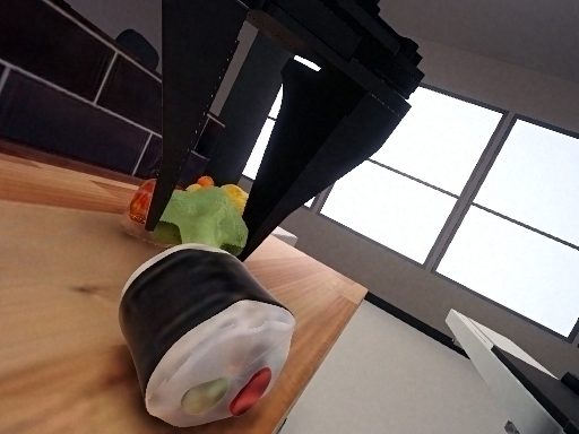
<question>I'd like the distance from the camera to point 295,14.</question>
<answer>about 9.3 centimeters</answer>
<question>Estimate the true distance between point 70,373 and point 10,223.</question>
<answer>about 7.9 centimeters</answer>
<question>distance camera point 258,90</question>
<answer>about 40.8 centimeters</answer>
